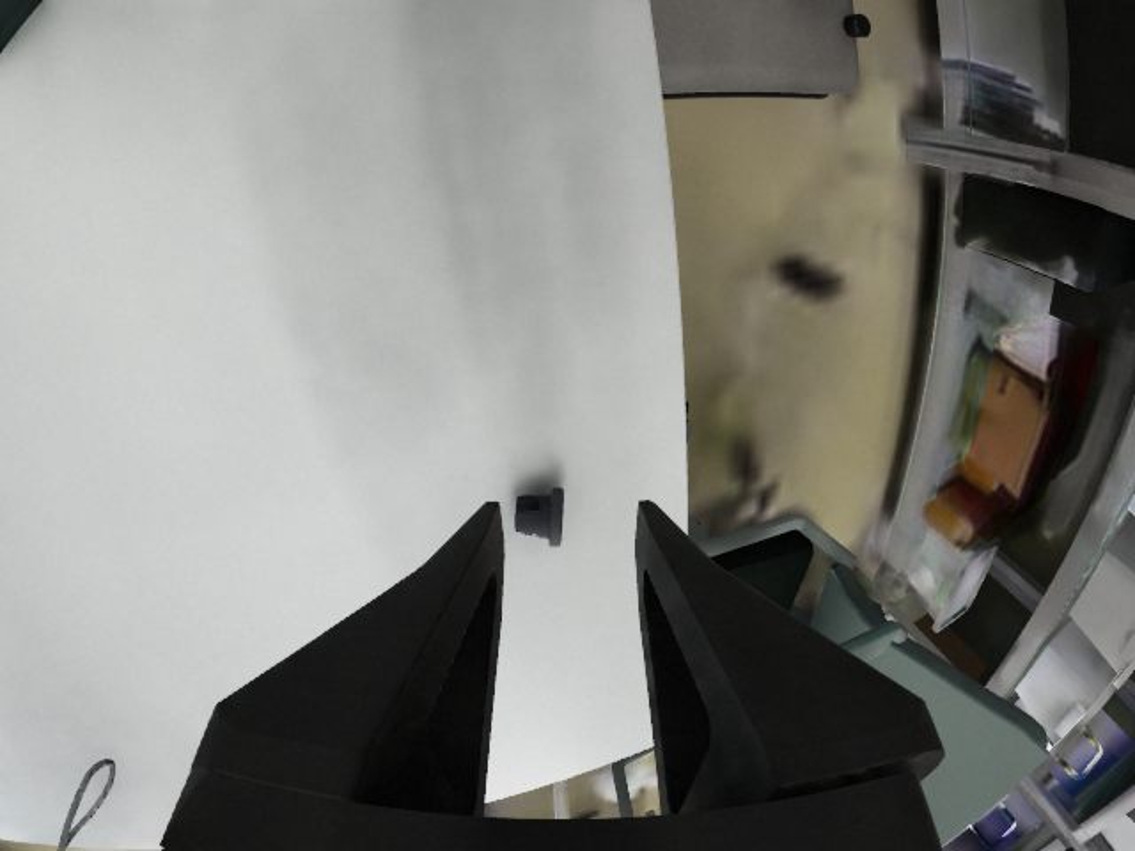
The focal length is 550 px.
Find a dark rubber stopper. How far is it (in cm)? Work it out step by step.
Position in the image: (541, 523)
Endpoints: (514, 517), (562, 517)
Span in the image = 562 - 514 = 48 px
Real span ≈ 1.5 cm
Distance = focal length · real span / span in the image = 550 · 1.5 / 48 = 17.2 cm
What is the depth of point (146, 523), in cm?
13.5
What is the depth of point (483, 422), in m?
0.157
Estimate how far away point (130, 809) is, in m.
0.195
